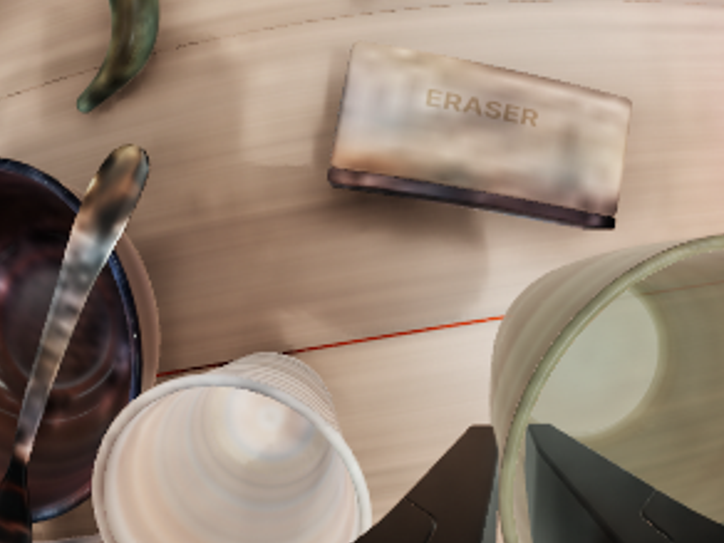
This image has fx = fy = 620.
- What distance separates the spot at (x=497, y=169) from the camera? Use metres.
- Approx. 0.240 m
- Which is the more faraway one, the metal utensil at (x=92, y=231) or the block eraser at (x=546, y=142)?
- The block eraser
- Estimate the camera's range to the spot at (x=169, y=539). Use metres.
- Approx. 0.204 m
